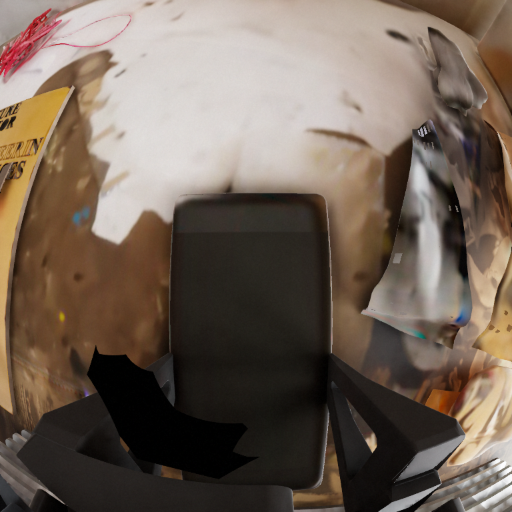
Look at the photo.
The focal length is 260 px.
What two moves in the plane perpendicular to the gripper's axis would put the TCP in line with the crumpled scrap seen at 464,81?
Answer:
Right 6.5 inches, up 7.0 inches
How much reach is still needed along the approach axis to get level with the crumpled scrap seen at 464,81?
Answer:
2.5 inches
